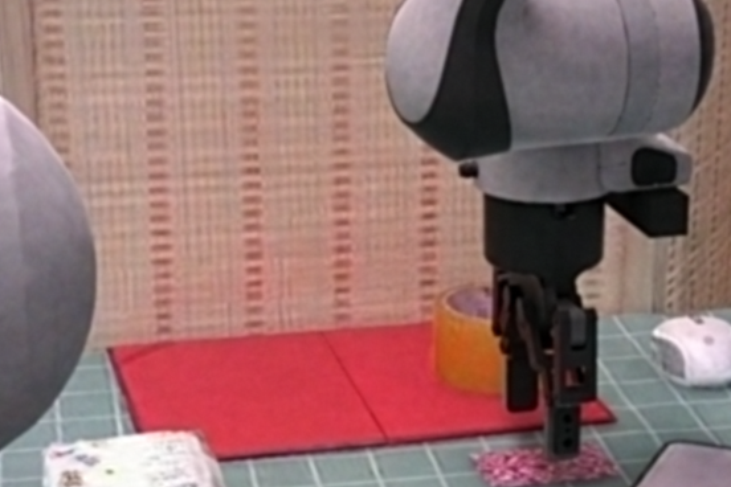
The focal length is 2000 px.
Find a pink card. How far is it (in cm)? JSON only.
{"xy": [530, 469], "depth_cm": 128.7}
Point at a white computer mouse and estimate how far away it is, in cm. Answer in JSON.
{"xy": [677, 344], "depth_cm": 144.3}
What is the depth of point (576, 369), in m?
1.232
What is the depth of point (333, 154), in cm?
148.9
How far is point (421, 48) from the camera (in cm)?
104.0
